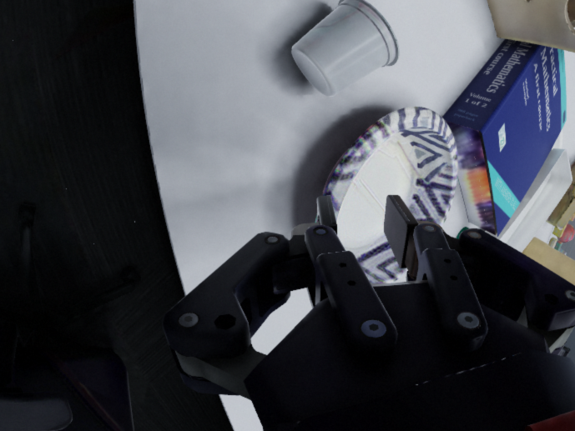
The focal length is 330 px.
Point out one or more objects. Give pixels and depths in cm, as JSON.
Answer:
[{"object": "coffee pod", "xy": [366, 50], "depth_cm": 15.6}]

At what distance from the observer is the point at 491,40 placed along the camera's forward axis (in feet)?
0.875

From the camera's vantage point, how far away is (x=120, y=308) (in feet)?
3.444

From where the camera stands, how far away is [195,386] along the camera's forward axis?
8.7 centimetres

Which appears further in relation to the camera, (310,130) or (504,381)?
(310,130)

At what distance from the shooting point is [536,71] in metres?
0.256

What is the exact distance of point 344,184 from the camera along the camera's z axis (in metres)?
0.195

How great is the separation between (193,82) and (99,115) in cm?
79.3

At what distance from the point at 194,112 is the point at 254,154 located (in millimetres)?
47

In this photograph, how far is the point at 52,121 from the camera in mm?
709

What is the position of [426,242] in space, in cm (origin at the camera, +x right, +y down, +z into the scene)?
(5.1, 1.0, 11.3)

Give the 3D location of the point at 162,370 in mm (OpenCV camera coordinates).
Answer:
(-552, 679, 1271)

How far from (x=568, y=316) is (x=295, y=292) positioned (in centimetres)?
21.6

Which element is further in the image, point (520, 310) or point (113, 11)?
point (113, 11)

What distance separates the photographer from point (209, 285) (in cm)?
9.6

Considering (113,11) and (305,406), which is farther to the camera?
(113,11)

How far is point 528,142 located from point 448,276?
328 millimetres

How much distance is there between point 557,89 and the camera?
30.4 centimetres
